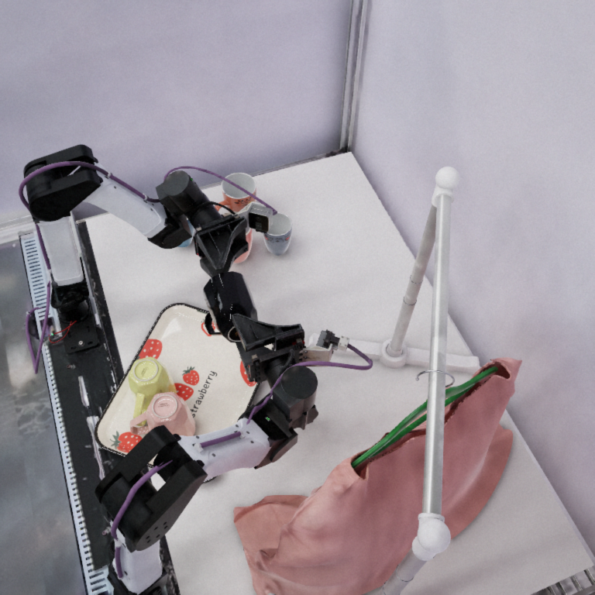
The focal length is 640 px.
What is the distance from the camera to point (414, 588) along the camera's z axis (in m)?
1.119

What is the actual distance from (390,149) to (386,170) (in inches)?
2.81

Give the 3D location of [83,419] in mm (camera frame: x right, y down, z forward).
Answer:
(-425, 242, 1277)

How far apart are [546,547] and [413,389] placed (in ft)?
1.229

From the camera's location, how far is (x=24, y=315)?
4.619 feet

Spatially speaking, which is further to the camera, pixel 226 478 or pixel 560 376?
pixel 226 478

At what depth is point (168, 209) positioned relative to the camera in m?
1.224

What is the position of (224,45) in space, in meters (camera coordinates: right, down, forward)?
(-0.156, -0.539, 1.376)

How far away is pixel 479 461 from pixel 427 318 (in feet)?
1.497

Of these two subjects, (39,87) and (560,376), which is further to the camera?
(39,87)

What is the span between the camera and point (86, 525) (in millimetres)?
1165

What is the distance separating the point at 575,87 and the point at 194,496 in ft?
3.049

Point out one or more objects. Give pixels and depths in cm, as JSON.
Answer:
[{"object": "black mug", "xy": [235, 297], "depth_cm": 112.1}, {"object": "green hanger", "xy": [375, 450], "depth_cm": 81.4}]

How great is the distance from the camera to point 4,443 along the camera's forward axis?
124.8cm

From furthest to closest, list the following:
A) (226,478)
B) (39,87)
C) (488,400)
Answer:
(39,87)
(226,478)
(488,400)

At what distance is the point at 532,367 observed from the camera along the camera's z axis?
1.214 metres

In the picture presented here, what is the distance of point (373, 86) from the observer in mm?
1515

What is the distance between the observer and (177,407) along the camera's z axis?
3.849 ft
